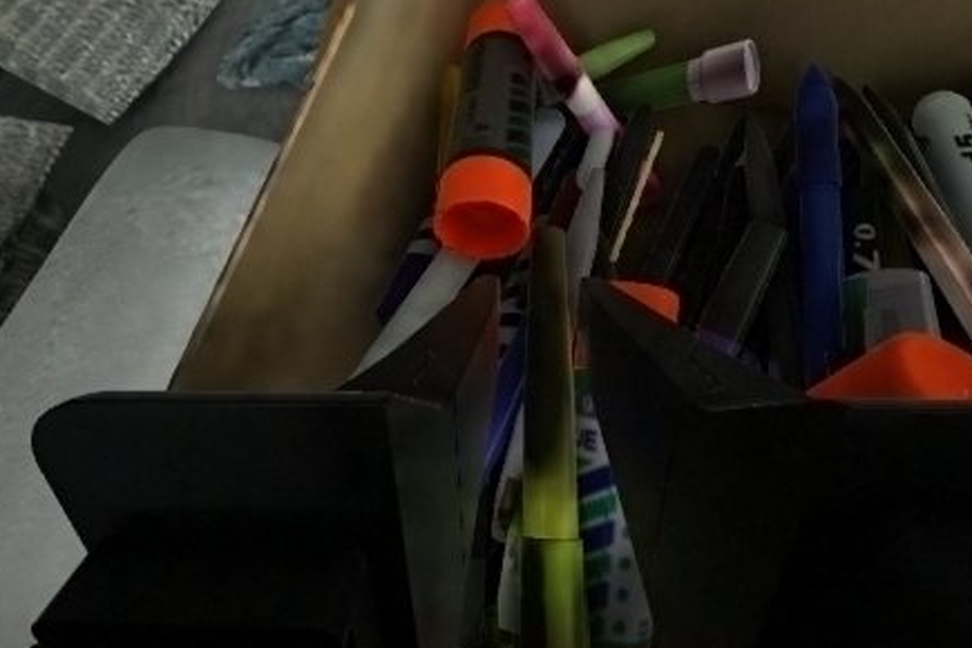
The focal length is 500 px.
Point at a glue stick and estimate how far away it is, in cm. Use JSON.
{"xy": [472, 224], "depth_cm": 15.0}
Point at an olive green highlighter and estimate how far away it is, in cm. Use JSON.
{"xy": [555, 405], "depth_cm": 12.1}
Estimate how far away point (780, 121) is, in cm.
20.2
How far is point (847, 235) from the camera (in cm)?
13.7
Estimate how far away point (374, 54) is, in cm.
13.8
